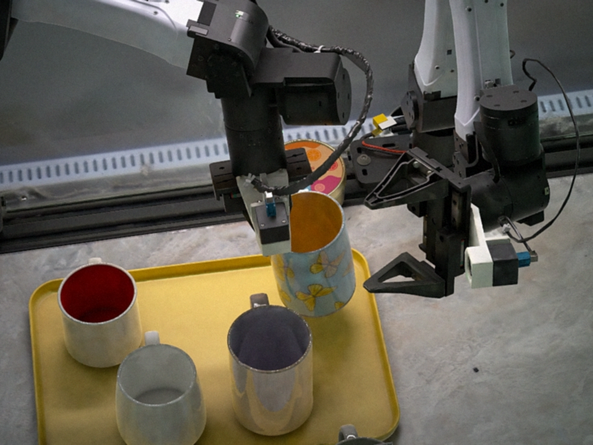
distance from camera to the surface at (445, 191)? Tell me briefly.
Looks like 1.86 m.
Would you say the white mug seen at (178, 411) is behind the surface at (577, 54), depth-wise, from the camera's view? Reply YES or NO.
NO
Not the pixel distance, the real one: how far is the white mug seen at (178, 411) from the surface at (135, 162)? Tell me briefly.
Around 0.43 m, point to point.
Straight-line distance, the surface at (383, 34) to the surface at (577, 54)? Tell me briefly.
Around 0.24 m, point to point.
Ranking the surface at (516, 12) and the surface at (553, 398) by distance from the camera, which comes out farther? Tell me briefly.
It would be the surface at (516, 12).
